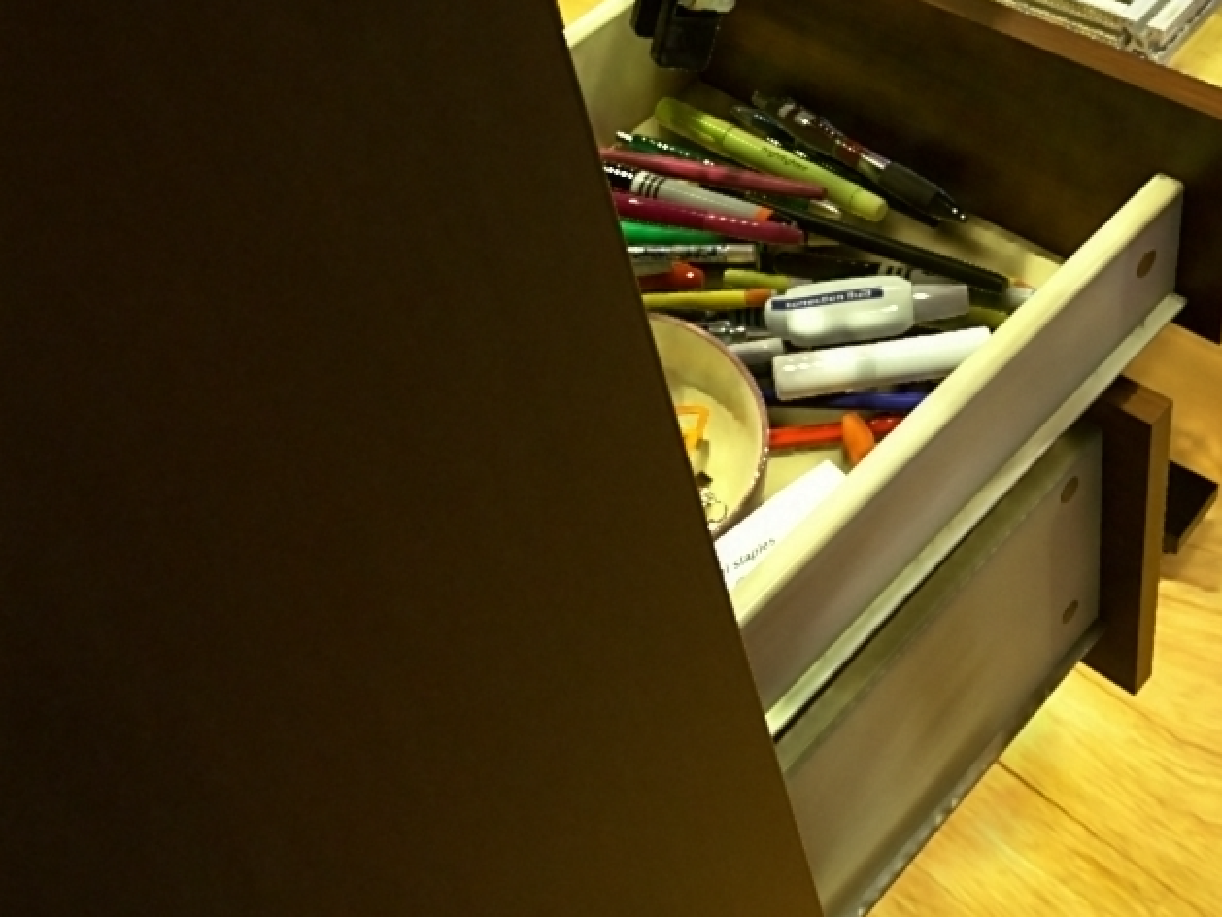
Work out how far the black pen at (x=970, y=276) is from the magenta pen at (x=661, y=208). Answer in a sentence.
The real-world distance between the black pen at (x=970, y=276) and the magenta pen at (x=661, y=208) is approximately 14.8 cm.
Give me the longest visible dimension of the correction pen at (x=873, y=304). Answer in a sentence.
Measured along its longest side, the correction pen at (x=873, y=304) is about 6.3 cm.
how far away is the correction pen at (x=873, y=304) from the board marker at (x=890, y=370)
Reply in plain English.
Straight-line distance, the board marker at (x=890, y=370) to the correction pen at (x=873, y=304): 3.7 cm.
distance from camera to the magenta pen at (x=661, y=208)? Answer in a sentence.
The range from the camera to the magenta pen at (x=661, y=208) is 69.6 cm.
